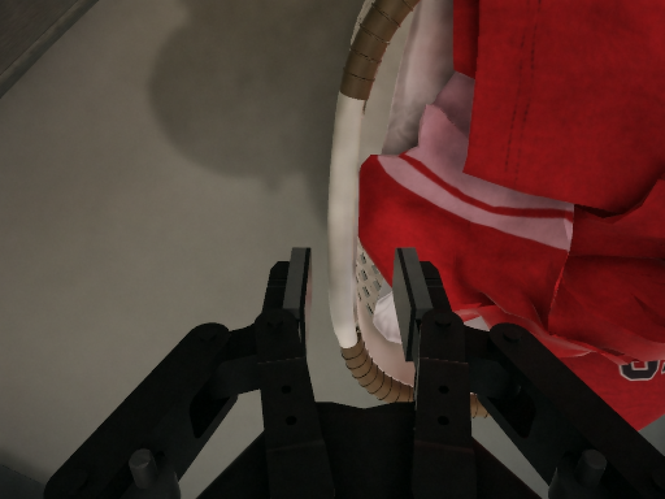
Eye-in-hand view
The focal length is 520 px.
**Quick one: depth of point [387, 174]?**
24.2 centimetres

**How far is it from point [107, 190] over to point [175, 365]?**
25.4 centimetres

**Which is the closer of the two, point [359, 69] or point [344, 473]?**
point [344, 473]

